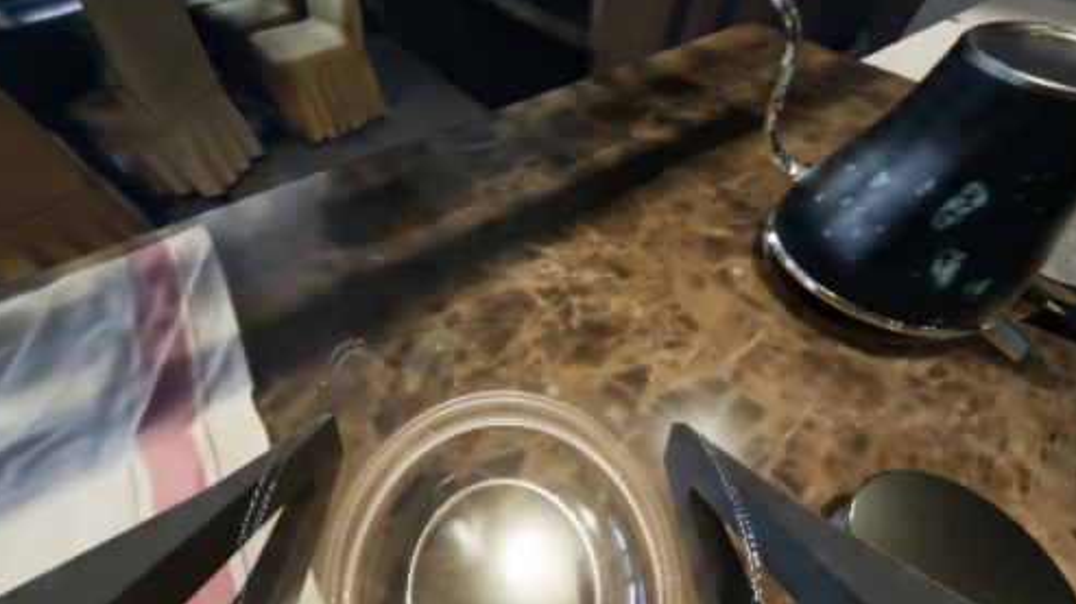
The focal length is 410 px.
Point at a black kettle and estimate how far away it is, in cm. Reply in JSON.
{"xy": [854, 247], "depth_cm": 26.8}
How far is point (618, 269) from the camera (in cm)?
34.9
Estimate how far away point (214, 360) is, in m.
0.300
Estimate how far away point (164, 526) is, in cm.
6.1
